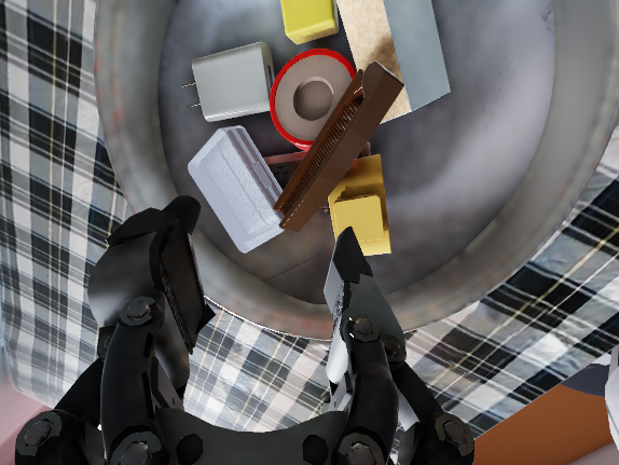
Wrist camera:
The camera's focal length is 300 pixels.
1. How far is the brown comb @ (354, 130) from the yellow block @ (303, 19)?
2.8 inches
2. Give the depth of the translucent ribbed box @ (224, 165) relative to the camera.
8.0 inches
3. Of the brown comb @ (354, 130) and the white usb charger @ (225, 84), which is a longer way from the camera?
the white usb charger
